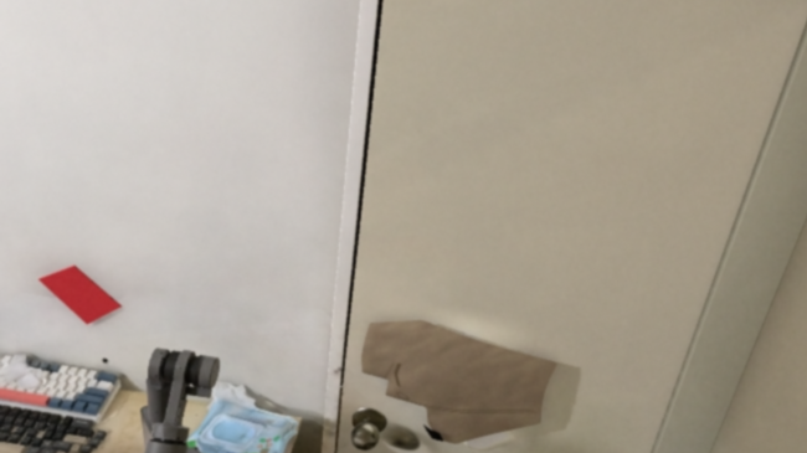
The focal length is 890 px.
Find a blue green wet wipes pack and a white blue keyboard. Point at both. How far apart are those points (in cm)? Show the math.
Blue green wet wipes pack: pixel (245, 446), depth ≈ 168.4 cm
White blue keyboard: pixel (78, 402), depth ≈ 172.4 cm
Gap in the image plane ≈ 33.9 cm
Depth gap = 172.4 - 168.4 = 4.0 cm
Straight-line distance = √(gap in the image plane² + depth gap²) = √(33.9² + 4.0²) = 34.1 cm
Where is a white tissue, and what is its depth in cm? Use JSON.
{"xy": [26, 372], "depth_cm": 175.1}
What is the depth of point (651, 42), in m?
1.31
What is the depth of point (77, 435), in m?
1.69
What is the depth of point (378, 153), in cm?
142.3
